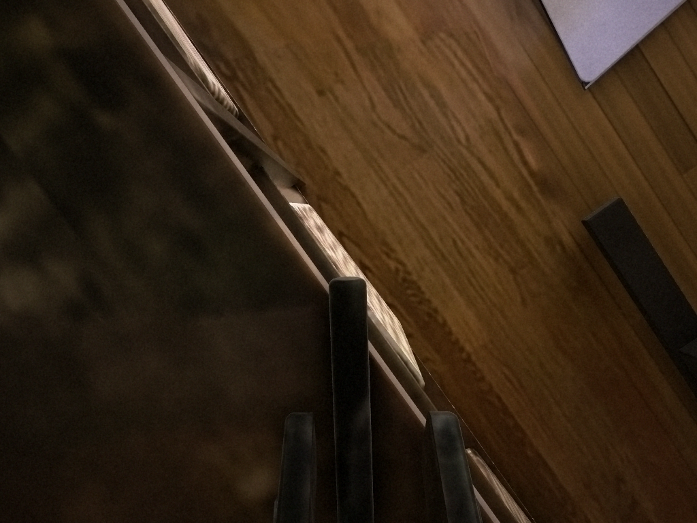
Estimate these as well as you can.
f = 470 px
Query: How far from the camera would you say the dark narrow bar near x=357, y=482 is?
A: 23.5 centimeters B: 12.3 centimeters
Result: B
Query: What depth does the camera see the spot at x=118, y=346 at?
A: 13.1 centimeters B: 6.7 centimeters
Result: A
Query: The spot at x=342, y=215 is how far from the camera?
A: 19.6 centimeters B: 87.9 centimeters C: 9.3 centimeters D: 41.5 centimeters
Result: B
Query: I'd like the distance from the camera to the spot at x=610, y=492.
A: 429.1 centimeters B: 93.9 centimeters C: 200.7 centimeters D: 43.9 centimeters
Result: B
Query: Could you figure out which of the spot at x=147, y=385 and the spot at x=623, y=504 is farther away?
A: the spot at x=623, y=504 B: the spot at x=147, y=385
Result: A
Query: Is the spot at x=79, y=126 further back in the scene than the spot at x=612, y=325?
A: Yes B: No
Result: B
